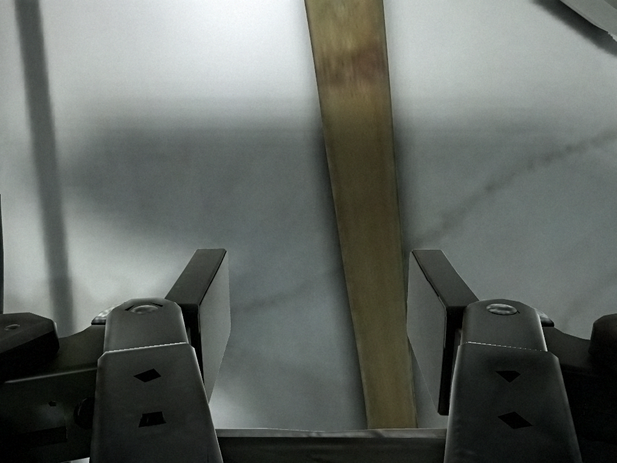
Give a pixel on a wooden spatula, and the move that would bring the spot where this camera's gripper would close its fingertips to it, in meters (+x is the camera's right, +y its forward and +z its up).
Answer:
[350, 122], offset (0.012, 0.055, 0.049)

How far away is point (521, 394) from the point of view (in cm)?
6.3

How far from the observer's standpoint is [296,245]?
218 millimetres

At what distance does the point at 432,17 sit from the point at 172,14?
0.086m

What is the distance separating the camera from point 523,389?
6.4cm

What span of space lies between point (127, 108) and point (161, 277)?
6.1 centimetres

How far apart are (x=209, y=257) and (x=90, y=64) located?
106 millimetres

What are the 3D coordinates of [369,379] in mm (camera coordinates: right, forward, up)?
(22, 223, -55)

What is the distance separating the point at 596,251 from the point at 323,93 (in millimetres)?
117

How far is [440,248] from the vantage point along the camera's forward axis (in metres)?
0.220

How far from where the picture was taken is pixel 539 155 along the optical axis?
212mm

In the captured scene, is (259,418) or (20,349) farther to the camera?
(259,418)

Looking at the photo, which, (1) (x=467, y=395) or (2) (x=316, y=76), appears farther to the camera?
(2) (x=316, y=76)

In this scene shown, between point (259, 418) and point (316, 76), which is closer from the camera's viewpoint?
point (316, 76)

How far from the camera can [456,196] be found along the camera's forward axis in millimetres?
215

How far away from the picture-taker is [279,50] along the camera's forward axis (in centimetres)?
20.1

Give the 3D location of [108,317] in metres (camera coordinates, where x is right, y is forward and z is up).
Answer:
(-0.031, 0.093, -0.013)

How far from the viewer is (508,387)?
6.4 cm
